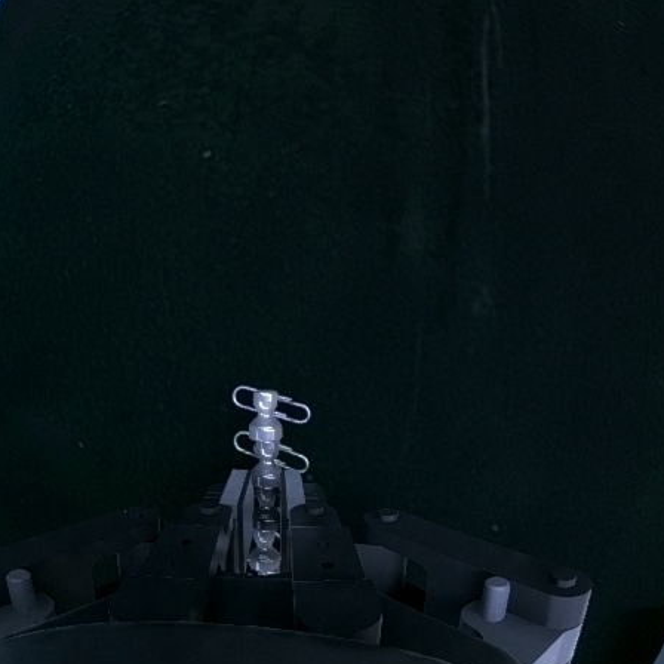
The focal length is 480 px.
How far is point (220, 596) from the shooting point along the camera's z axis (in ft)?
0.240

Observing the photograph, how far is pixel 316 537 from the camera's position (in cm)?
8.8

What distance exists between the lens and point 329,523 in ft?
0.351

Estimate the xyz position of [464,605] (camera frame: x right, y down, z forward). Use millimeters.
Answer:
(28, 55, 84)

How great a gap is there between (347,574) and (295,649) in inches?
2.01

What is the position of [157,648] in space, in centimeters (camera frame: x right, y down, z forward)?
(-1.1, 2.0, 2.4)

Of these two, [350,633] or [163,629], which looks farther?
[350,633]

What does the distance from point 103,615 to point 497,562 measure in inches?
2.92

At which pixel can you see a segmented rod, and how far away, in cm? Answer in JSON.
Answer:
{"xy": [266, 424], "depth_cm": 14.9}

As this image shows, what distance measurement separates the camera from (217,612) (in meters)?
0.068

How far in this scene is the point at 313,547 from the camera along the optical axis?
0.274 ft

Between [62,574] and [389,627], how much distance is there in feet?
0.216

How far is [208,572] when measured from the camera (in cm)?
7.2

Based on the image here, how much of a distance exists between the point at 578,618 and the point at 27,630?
0.310ft

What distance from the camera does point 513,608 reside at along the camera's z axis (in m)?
0.076

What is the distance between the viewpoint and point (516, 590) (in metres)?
0.076

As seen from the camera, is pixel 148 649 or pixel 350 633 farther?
pixel 350 633
